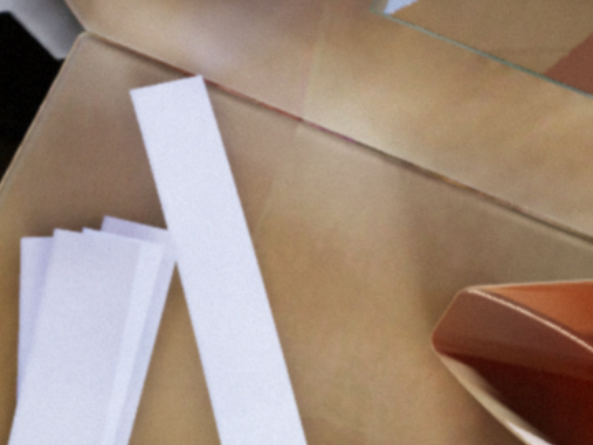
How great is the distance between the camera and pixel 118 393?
11.4 cm

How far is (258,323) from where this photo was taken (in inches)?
4.75

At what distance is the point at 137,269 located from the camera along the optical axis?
11.8cm

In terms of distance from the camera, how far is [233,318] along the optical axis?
120mm

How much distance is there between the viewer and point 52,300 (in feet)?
0.372

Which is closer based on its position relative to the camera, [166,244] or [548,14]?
[548,14]

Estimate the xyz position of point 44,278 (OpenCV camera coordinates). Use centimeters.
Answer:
(-5.8, 1.3, 11.4)

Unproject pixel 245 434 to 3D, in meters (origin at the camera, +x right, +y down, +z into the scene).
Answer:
(-0.012, 0.048, 0.116)

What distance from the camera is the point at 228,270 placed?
122 millimetres

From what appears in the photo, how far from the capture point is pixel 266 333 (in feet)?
0.395

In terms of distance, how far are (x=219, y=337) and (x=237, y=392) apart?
13 millimetres

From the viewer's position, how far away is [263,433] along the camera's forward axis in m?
0.116

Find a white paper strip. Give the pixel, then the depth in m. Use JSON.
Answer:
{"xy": [237, 395], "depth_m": 0.117}

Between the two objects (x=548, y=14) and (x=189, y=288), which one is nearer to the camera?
(x=548, y=14)

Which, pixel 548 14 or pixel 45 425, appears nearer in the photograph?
pixel 548 14

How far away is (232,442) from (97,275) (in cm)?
4.8

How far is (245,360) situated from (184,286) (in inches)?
0.88
